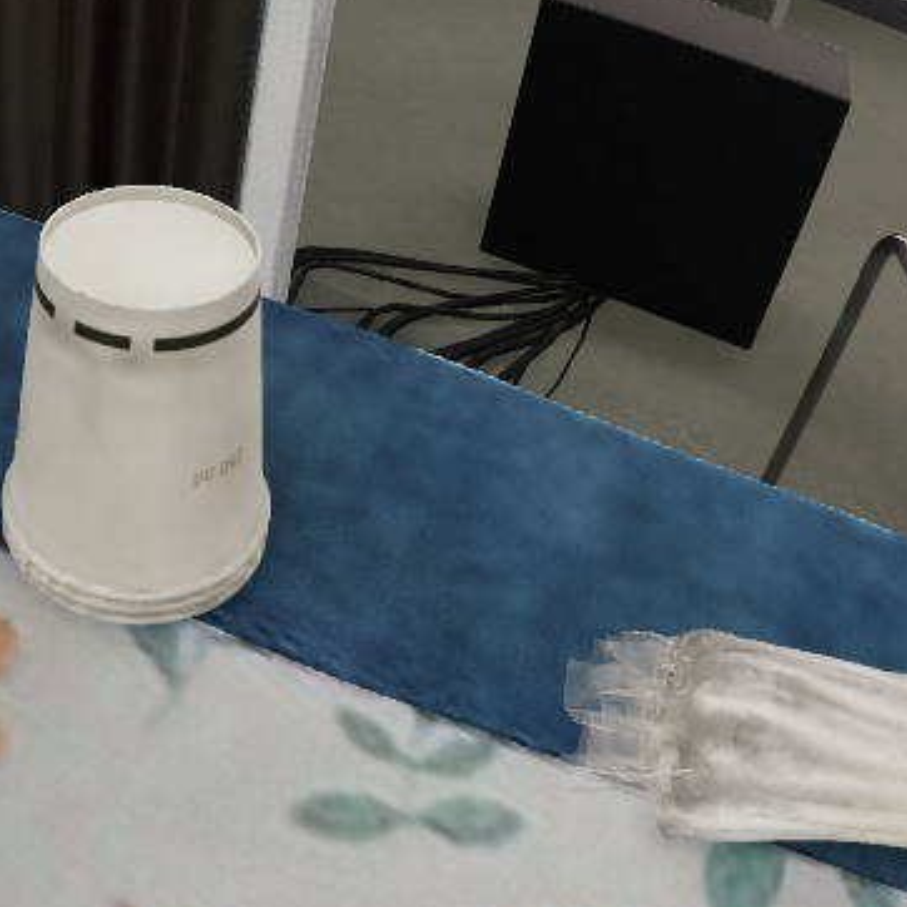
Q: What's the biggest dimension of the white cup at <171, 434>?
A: 11.4 centimetres
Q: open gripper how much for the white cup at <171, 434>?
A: 6.0 centimetres
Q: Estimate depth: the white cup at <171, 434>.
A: 29.1 centimetres
